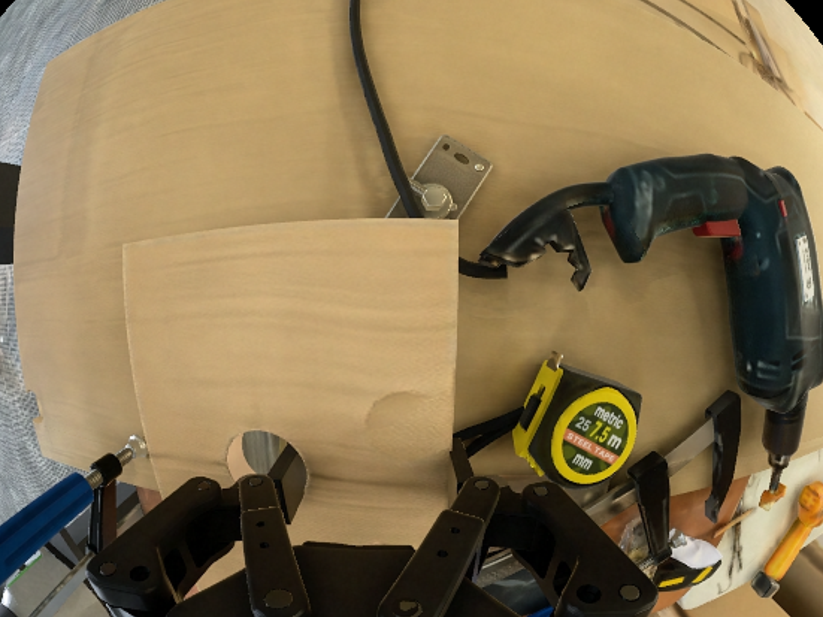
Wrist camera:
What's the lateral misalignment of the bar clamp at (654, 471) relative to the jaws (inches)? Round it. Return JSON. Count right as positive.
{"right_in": 8}
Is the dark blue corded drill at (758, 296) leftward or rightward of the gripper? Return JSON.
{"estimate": "right"}
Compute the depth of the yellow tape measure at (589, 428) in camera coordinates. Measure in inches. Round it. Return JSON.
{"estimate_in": 7}
